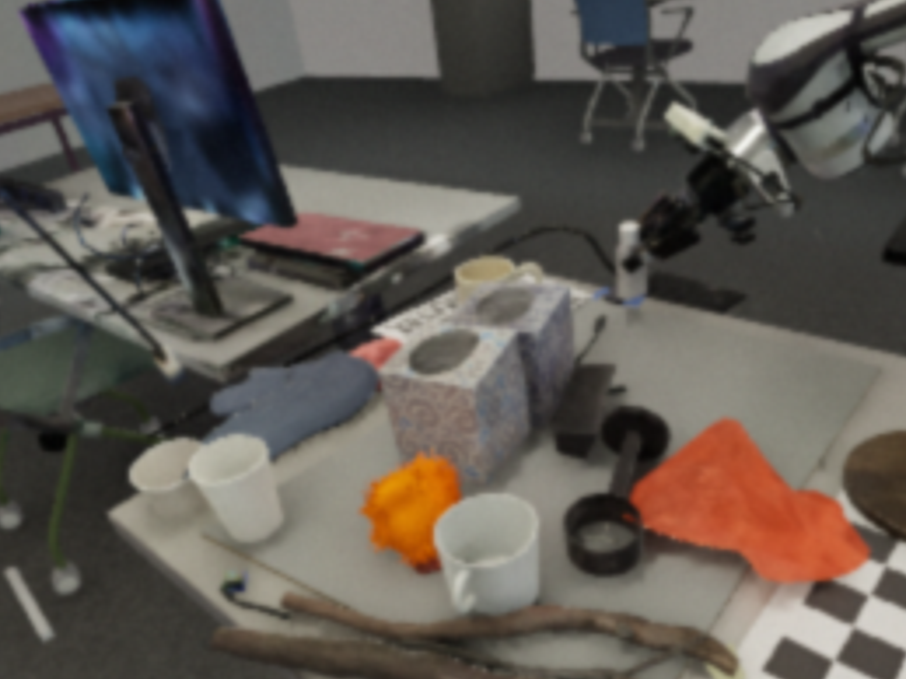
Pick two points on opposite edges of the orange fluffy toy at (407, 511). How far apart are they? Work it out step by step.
Physical size ≈ 9.0 cm
Endpoints: (397, 549), (424, 455)
Apparent size = √((424 - 397)² + (549 - 455)²) = 98 px
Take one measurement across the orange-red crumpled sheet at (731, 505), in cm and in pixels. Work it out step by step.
Physical size ≈ 17.5 cm
Endpoints: (671, 458), (825, 580)
Apparent size = √((825 - 671)² + (580 - 458)²) = 196 px
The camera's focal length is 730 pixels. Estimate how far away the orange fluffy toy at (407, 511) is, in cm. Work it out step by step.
Depth = focal length × physical size / apparent size = 730 × 9.0 / 98 = 67.0 cm
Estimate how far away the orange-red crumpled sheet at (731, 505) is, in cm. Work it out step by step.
Depth = focal length × physical size / apparent size = 730 × 17.5 / 196 = 65.2 cm
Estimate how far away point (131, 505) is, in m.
0.85
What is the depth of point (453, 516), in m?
0.65
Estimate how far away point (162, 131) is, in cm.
110.7
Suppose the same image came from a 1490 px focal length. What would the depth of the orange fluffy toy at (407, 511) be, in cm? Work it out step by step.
Depth = focal length × physical size / apparent size = 1490 × 9.0 / 98 = 136.8 cm
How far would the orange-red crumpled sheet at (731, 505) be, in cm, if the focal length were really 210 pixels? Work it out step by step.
Depth = focal length × physical size / apparent size = 210 × 17.5 / 196 = 18.8 cm
